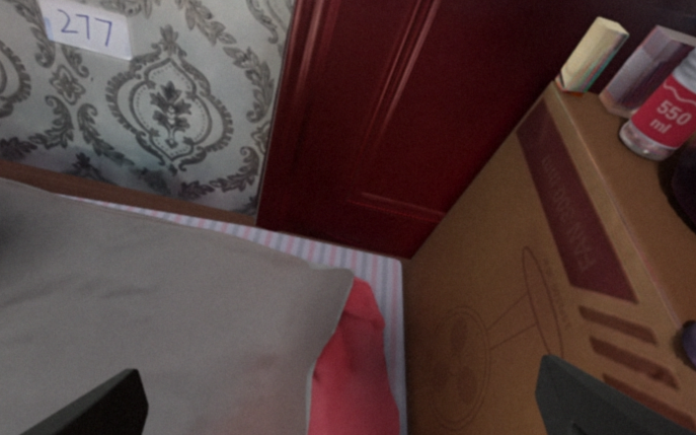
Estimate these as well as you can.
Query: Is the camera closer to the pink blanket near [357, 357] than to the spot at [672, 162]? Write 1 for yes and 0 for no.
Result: 0
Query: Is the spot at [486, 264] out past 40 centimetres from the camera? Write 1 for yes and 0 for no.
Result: 1
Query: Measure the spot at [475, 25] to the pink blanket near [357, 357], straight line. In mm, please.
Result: Approximately 574 millimetres.
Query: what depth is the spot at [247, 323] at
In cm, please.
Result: The camera is 74.6 centimetres from the spot at [247, 323].
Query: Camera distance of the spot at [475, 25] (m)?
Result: Maybe 0.591 metres.
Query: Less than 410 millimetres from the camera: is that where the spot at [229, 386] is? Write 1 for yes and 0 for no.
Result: 0
